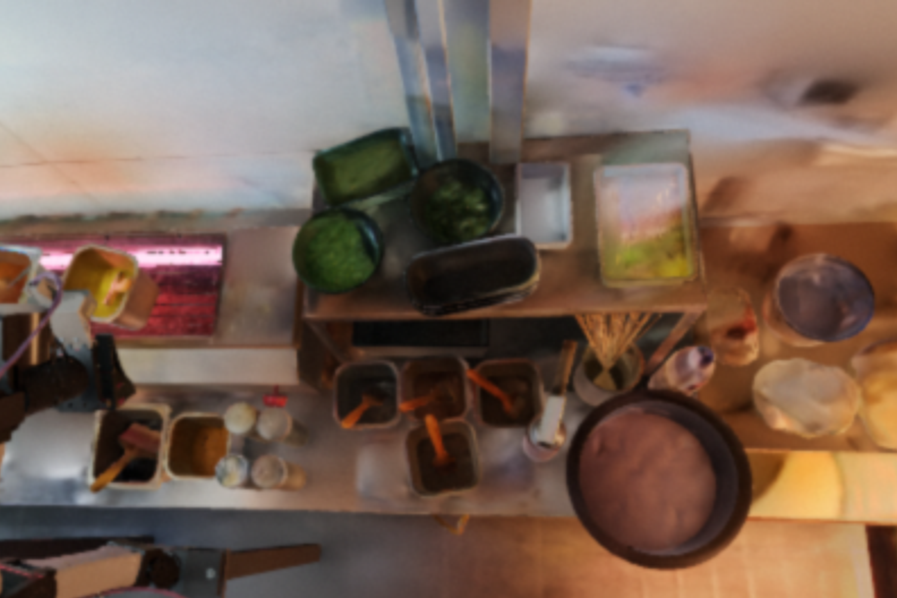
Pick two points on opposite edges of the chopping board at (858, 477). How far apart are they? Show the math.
Actual size ≈ 12.0 cm
Opposite edges: (857, 520), (859, 453)
Size in the image = √((859 - 857)² + (520 - 453)²) = 67 px
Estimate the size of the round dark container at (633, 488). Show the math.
Actual size ≈ 30.2 cm
Opposite edges: (566, 479), (751, 479)
Size in the image = 751 - 566 = 185 px
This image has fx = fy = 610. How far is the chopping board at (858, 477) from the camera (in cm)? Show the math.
Distance from the camera = focal length × actual size / size in the image = 610 × 12.0 / 67 = 109.3 cm
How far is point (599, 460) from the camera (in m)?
1.14
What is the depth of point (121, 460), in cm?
125.0
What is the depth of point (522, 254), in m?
0.90
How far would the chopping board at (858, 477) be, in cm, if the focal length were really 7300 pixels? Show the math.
Distance from the camera = focal length × actual size / size in the image = 7300 × 12.0 / 67 = 1307.5 cm
